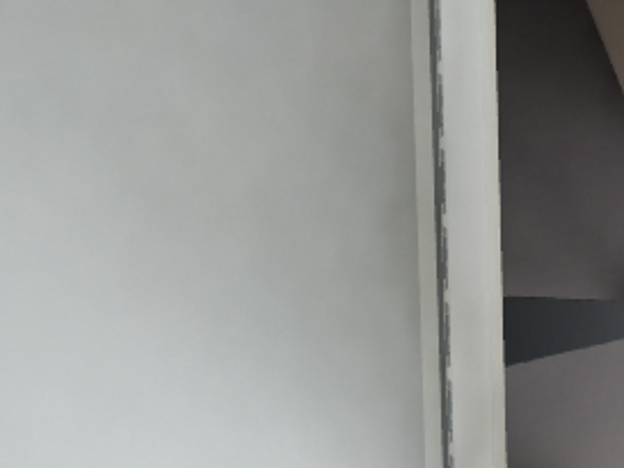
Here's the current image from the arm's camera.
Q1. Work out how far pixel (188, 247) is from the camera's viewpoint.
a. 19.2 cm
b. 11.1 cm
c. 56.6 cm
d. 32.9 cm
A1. a

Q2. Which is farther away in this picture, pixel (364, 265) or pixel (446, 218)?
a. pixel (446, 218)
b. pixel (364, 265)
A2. b

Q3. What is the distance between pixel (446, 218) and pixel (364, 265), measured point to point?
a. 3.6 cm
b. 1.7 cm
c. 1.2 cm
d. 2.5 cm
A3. a

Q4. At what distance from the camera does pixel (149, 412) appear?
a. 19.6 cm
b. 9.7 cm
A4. a

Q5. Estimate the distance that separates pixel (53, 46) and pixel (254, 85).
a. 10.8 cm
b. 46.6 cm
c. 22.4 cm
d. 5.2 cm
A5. d

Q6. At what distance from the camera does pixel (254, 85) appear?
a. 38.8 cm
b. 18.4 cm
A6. b

